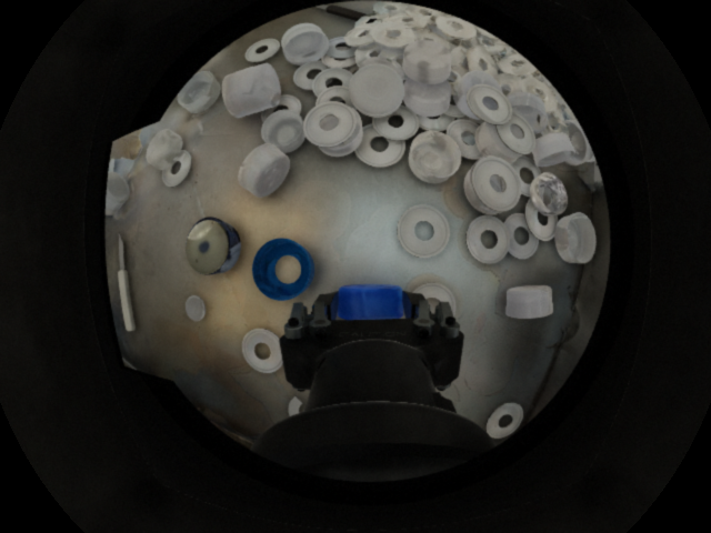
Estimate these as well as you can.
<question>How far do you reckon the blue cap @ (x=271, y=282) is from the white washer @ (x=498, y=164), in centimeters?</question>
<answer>26.8 centimeters or so.</answer>
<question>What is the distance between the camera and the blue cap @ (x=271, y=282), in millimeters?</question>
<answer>Estimated at 268 millimeters.</answer>
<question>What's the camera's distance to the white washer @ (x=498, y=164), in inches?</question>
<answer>The depth is 9.0 inches.</answer>
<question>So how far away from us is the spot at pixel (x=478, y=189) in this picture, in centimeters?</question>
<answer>Its depth is about 22.8 centimeters.</answer>
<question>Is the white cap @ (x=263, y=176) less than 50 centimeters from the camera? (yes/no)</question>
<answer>Yes.</answer>
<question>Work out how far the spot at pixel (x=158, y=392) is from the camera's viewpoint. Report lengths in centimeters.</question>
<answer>1.2 centimeters.</answer>
